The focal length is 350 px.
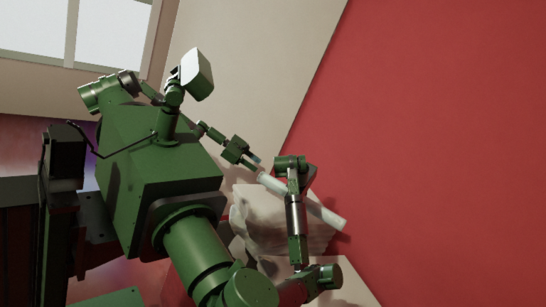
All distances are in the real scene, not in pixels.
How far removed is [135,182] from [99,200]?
0.736 ft

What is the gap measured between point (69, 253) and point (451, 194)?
39.24 inches

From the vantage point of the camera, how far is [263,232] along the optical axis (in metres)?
1.237

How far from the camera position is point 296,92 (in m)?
1.644

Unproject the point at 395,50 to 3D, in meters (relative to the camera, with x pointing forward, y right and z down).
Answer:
(1.226, 0.432, -0.361)

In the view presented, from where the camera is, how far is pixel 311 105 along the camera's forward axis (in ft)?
5.266

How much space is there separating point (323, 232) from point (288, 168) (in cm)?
45.1

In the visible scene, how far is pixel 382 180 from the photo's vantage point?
49.03 inches

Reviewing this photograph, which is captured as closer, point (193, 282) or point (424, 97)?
point (193, 282)

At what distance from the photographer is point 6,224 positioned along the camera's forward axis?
24.45 inches

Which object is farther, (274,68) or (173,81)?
(274,68)

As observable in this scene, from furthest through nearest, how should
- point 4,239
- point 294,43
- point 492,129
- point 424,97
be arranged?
point 294,43
point 424,97
point 492,129
point 4,239

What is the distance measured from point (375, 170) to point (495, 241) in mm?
446

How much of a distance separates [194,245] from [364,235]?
86.6 cm

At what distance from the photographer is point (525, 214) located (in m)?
0.871

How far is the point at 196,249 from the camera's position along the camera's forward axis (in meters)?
0.592

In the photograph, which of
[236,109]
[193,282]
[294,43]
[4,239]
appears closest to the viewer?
[193,282]

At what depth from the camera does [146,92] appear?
137.0 centimetres

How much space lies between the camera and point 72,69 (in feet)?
7.828

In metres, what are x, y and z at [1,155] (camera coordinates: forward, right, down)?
(2.059, -1.603, 0.010)

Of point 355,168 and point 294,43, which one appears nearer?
point 355,168

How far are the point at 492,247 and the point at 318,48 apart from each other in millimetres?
1008

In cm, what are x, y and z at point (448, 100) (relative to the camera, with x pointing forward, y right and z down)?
(105.3, 53.2, -16.0)
